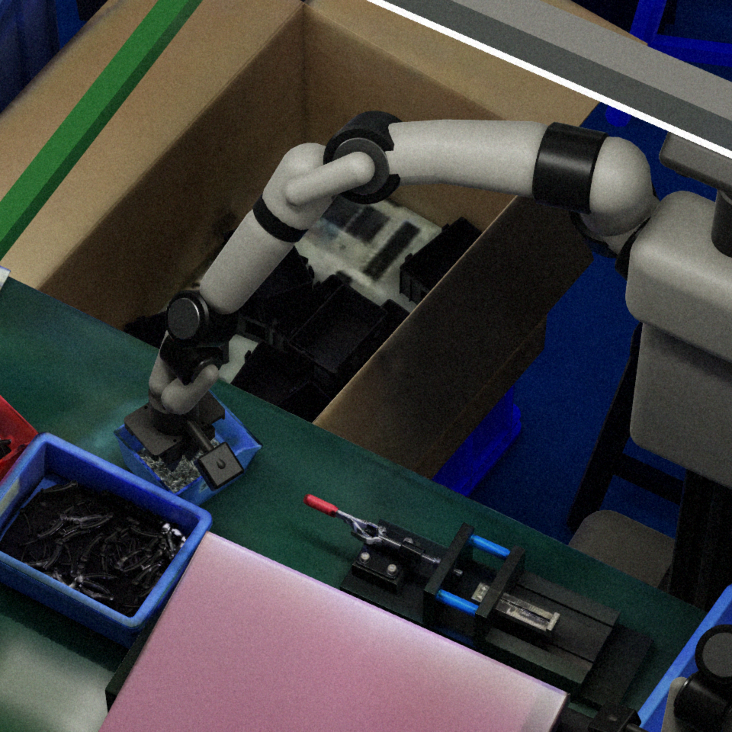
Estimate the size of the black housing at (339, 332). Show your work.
True size ≈ 13.9 cm
Edge pixels: (299, 376), (370, 300)
Size in pixels = √((370 − 299)² + (376 − 300)²) = 104 px
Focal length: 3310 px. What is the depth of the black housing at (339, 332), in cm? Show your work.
Distance from the camera = focal length × true size / size in pixels = 3310 × 13.9 / 104 = 442.4 cm
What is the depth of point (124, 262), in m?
4.389
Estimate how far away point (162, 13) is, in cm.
301.7
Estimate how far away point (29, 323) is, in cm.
405.5
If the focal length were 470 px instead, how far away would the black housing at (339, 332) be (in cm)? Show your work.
Distance from the camera = focal length × true size / size in pixels = 470 × 13.9 / 104 = 62.8 cm
